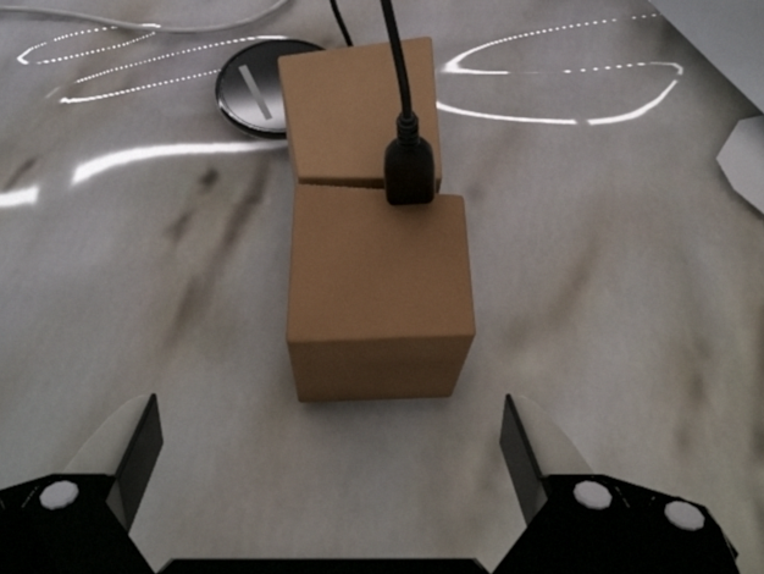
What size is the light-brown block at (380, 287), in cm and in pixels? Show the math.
Real span ≈ 7.3 cm
Edges: (380, 189), (380, 400)
Span in pixels = 400 − 189 = 211 px
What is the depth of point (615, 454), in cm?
22.9
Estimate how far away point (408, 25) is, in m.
0.34
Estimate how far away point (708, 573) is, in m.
0.11
